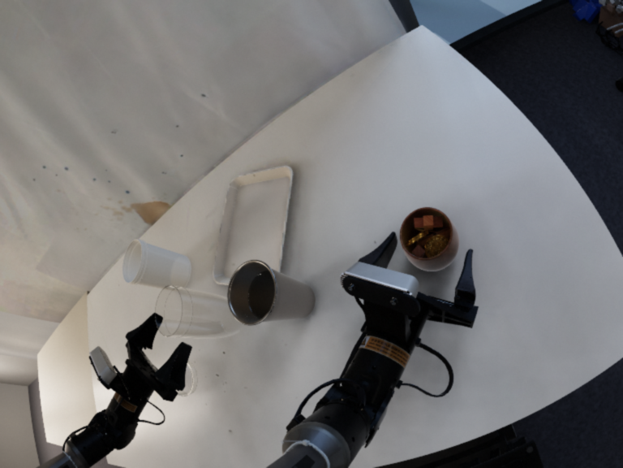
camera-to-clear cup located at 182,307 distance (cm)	42
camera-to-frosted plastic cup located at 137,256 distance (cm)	63
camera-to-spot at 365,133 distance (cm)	52
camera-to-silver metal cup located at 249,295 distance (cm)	44
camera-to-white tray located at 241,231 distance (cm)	61
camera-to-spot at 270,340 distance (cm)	51
